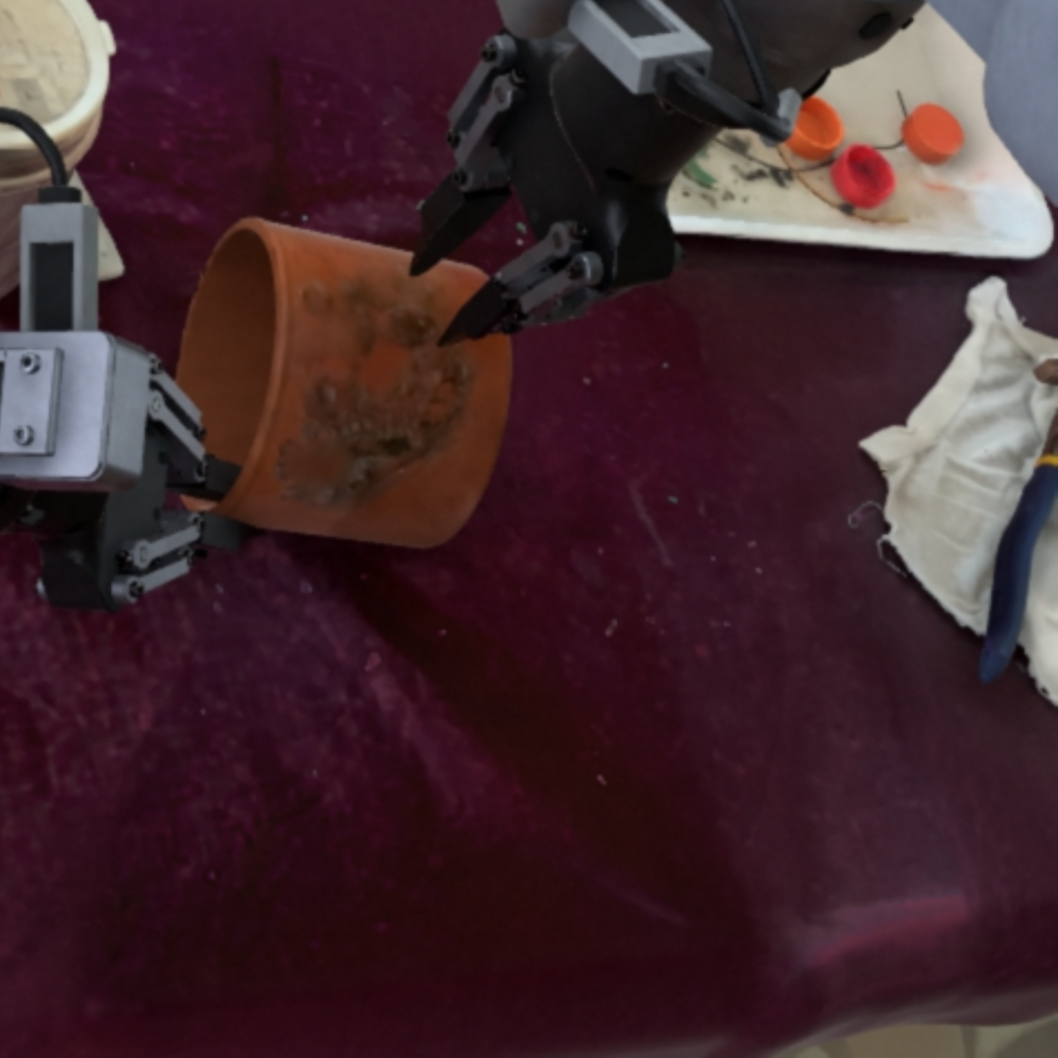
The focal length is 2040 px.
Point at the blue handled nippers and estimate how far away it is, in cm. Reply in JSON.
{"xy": [1010, 555], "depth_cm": 95.8}
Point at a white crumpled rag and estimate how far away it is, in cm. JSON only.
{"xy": [954, 542], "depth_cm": 96.9}
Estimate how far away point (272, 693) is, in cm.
80.1
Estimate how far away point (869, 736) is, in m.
0.911
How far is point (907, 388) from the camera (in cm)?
101.5
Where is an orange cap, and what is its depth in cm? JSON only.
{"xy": [934, 141], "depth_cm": 107.8}
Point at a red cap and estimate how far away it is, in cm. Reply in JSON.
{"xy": [869, 181], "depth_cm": 106.1}
